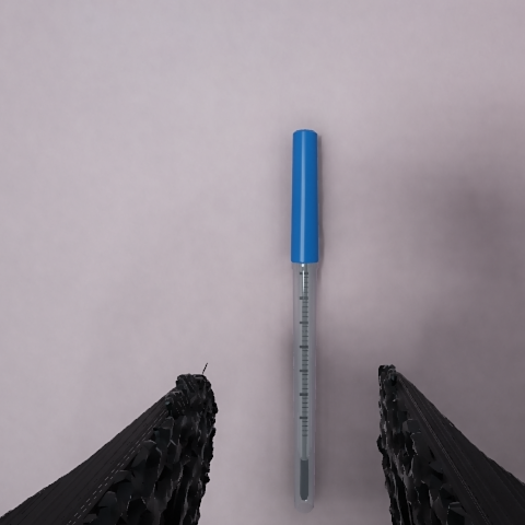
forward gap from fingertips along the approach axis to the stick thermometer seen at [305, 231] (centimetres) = 5.0
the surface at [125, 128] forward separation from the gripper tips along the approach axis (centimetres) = 7.0
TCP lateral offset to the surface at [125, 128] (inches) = left by 2.2
